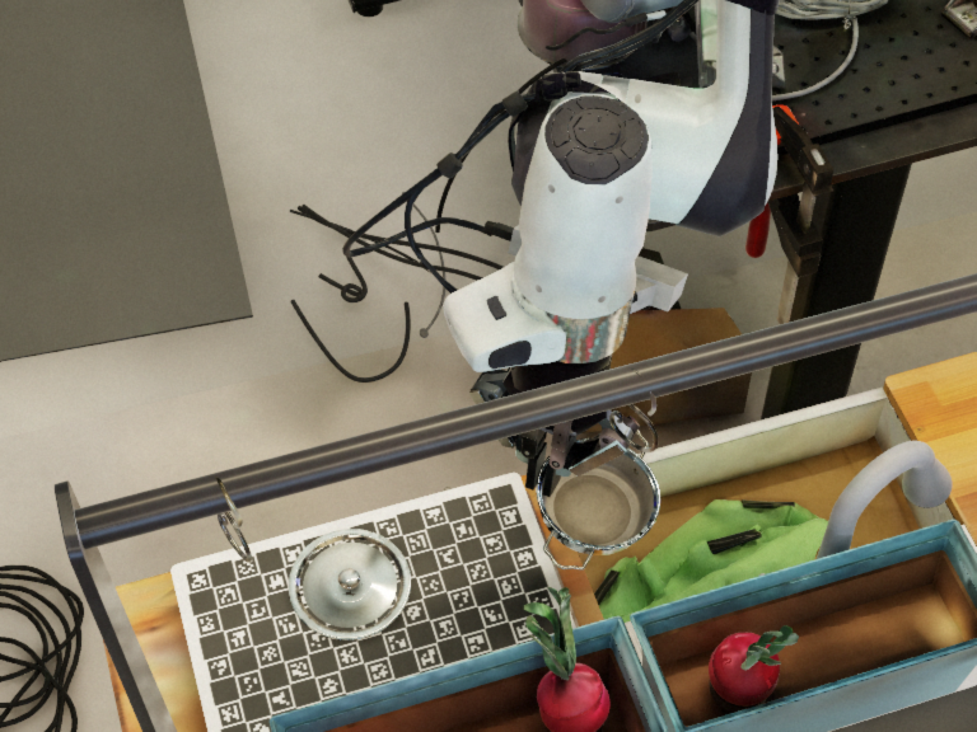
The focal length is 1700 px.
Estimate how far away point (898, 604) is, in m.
1.30
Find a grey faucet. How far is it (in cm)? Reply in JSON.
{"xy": [930, 474], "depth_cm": 128.8}
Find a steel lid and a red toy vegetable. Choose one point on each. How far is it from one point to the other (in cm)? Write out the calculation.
Steel lid: at (349, 573), depth ≈ 137.3 cm
Red toy vegetable: at (748, 679), depth ≈ 120.5 cm
Offset in the image plane ≈ 30.1 cm
Depth offset = 137.3 - 120.5 = 16.8 cm
Total distance = √(offset in the image plane² + depth offset²) = √(30.1² + 16.8²) = 34.5 cm
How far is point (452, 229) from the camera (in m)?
2.40
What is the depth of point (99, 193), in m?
2.44
